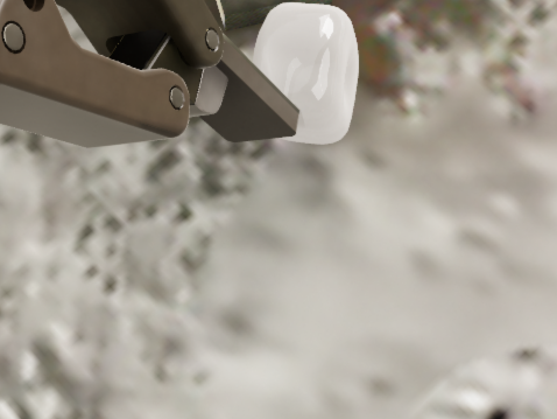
Looking through the camera, the point at (0, 22) is about 208mm away.
Given the point at (218, 70) and the point at (125, 83), the farther one from the lens is the point at (218, 70).
From the look of it, the point at (272, 111) is 287mm from the camera.
Between the point at (157, 56) and the point at (224, 121), the object deeper in the scene is the point at (224, 121).
Along the camera's viewing axis, the point at (185, 71) is 263mm out.
